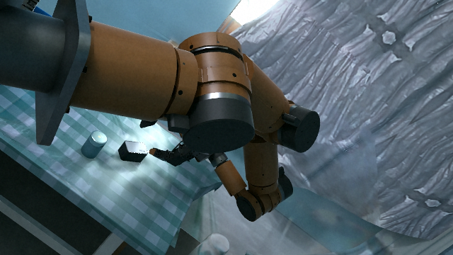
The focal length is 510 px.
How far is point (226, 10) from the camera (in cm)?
177.0
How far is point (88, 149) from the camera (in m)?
1.26
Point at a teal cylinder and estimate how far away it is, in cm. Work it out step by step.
Pixel: (92, 152)
Opposite edges: (83, 144), (98, 154)
Size in pixels = sqrt((98 - 83)^2 + (154 - 144)^2) = 18 px
Actual size ≈ 4.4 cm
Depth = focal length * actual size / size in pixels = 510 * 4.4 / 18 = 124.7 cm
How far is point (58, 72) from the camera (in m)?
0.70
